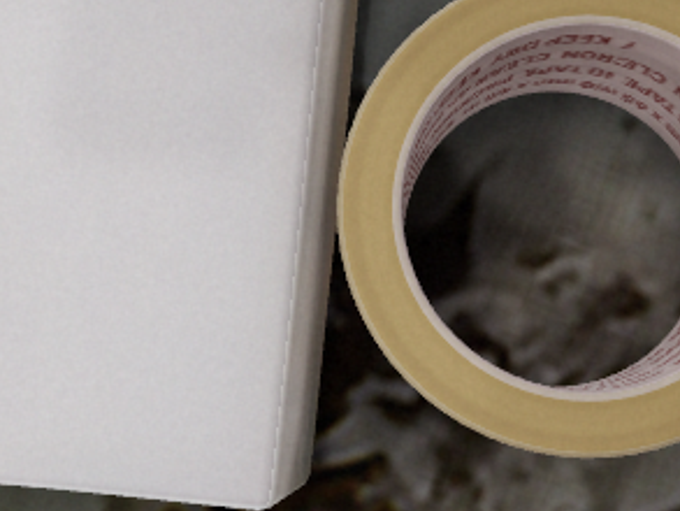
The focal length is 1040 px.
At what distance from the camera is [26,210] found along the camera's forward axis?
211 mm

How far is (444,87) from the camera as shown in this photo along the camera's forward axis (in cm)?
20.8

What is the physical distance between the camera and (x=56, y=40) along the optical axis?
214 mm

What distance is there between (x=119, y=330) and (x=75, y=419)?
0.02 m

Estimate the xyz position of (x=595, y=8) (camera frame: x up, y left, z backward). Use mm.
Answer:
(49, -50, -208)

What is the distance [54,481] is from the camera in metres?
0.21

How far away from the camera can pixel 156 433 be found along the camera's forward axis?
0.20 m

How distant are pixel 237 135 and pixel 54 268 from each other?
45 millimetres

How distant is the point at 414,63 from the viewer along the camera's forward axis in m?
0.21

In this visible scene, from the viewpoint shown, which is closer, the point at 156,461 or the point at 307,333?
the point at 156,461

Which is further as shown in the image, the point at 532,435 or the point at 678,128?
the point at 678,128

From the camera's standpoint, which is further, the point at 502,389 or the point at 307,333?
the point at 307,333

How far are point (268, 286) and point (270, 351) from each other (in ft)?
0.04

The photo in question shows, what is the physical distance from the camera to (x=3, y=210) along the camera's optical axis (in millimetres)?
211

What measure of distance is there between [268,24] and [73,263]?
6.2cm

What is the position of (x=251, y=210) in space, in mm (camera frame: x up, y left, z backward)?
(9, 18, -208)

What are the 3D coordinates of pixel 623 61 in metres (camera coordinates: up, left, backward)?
(0.042, -0.061, -0.225)

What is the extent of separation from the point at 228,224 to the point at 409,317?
0.04m

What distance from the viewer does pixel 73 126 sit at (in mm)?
212

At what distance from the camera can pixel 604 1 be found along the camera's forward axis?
20.8 centimetres

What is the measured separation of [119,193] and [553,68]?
101 millimetres
